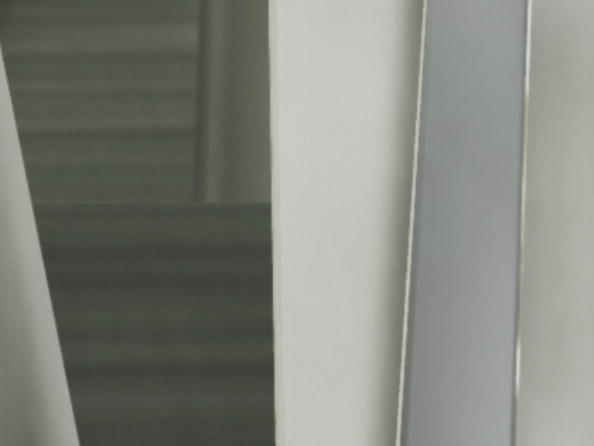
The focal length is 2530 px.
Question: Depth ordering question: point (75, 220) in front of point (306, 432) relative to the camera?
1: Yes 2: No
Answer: 2

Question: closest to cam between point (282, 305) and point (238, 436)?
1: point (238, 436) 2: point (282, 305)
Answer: 2

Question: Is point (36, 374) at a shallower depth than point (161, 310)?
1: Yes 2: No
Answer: 1

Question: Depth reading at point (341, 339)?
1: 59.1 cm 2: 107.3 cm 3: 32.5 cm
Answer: 1

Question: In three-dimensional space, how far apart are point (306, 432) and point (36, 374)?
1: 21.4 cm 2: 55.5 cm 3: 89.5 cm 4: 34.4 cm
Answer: 2

